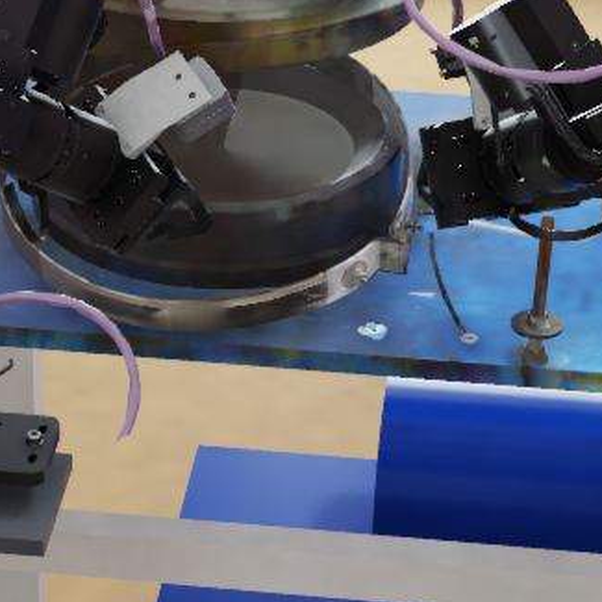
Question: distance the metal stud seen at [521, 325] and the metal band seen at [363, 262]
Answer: Just about 0.13m.

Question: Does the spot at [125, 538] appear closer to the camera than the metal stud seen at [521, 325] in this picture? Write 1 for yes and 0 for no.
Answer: 0

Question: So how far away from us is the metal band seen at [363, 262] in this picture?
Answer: The depth is 2.24m.

